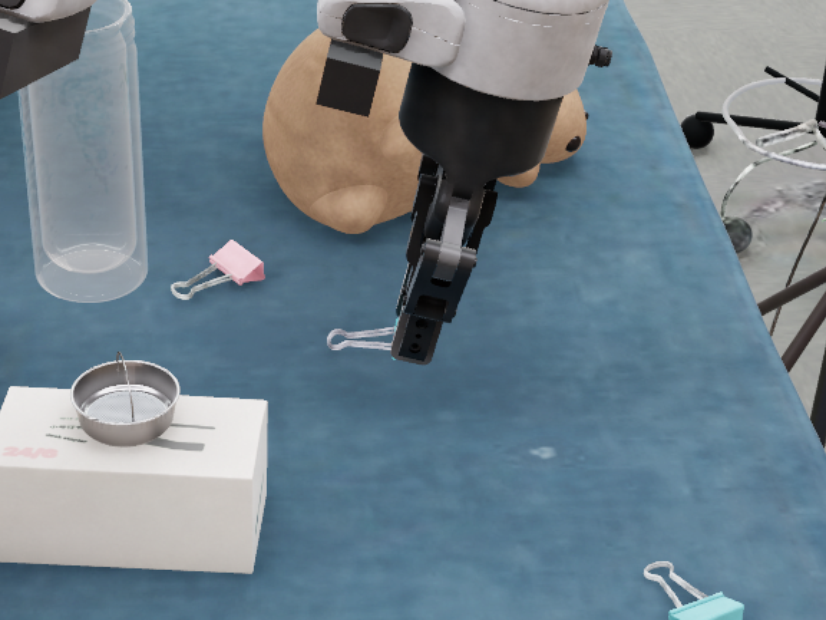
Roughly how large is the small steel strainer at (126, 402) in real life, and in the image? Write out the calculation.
Actual size ≈ 5.1 cm
Opposite edges: (73, 384), (173, 419)
Size in the image = √((173 - 73)² + (419 - 384)²) = 106 px
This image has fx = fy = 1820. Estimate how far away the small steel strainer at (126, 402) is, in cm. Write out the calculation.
Distance = focal length · actual size / size in the image = 1820 · 5.1 / 106 = 87.6 cm
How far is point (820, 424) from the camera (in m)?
2.01
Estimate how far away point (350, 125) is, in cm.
110.7
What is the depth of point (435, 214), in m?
0.88
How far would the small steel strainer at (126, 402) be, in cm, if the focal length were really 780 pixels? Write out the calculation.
Distance = focal length · actual size / size in the image = 780 · 5.1 / 106 = 37.5 cm
